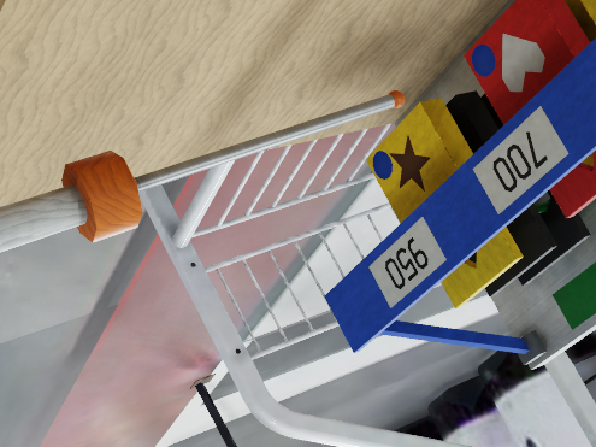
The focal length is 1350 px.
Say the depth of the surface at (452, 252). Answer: 72.7 centimetres
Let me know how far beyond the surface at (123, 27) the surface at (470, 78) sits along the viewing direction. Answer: 23.5 centimetres
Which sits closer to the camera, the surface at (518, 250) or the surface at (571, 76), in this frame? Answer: the surface at (571, 76)
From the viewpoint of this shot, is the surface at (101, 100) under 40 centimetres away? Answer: nope
